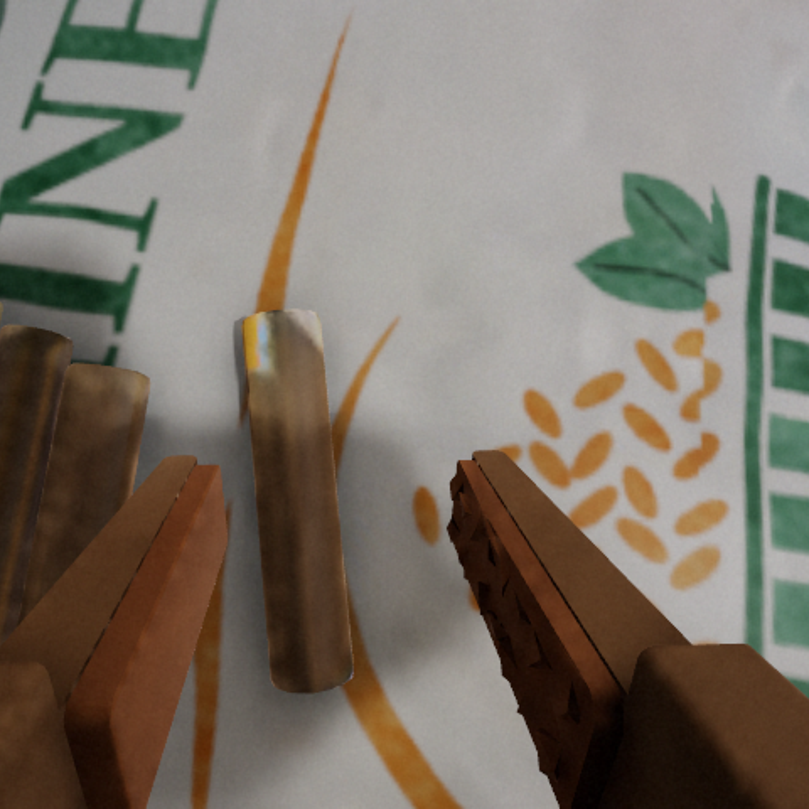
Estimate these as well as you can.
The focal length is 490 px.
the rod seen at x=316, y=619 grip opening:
16 mm
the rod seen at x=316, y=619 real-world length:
75 mm
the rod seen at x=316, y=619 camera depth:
96 mm
